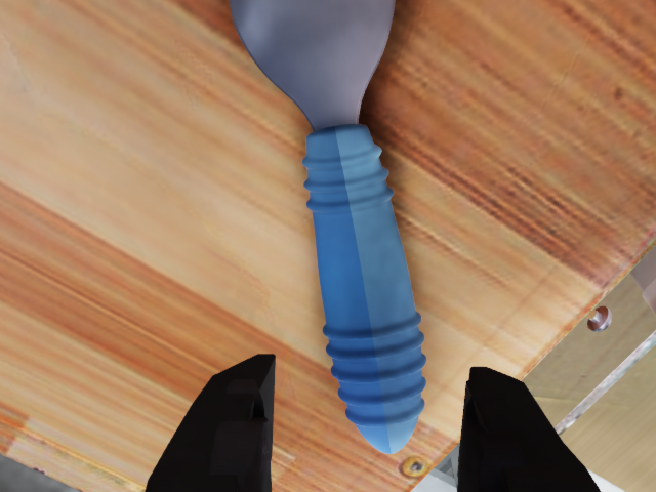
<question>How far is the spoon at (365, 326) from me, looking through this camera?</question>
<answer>19.0 centimeters</answer>
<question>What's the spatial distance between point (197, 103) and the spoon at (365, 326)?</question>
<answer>6.7 centimeters</answer>
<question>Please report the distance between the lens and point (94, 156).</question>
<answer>18.2 centimeters</answer>
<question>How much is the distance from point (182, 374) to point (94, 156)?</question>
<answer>6.5 centimeters</answer>
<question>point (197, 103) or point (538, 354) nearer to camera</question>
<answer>point (197, 103)</answer>
